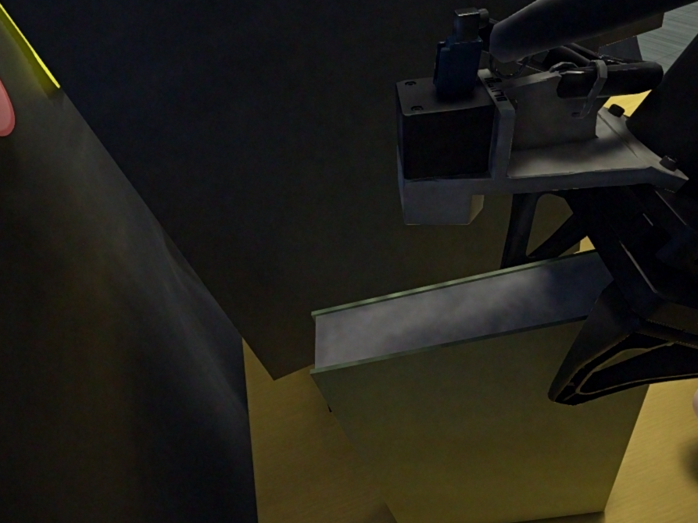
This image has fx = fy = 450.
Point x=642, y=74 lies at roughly fourteen centimetres from the camera.
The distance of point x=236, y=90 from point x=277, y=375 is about twenty-six centimetres.
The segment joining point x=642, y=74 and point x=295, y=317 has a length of twenty-nine centimetres.
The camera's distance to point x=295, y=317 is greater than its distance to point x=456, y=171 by twenty-two centimetres.
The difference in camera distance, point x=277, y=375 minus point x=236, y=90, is sixteen centimetres.
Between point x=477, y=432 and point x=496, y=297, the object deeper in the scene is point x=477, y=432.
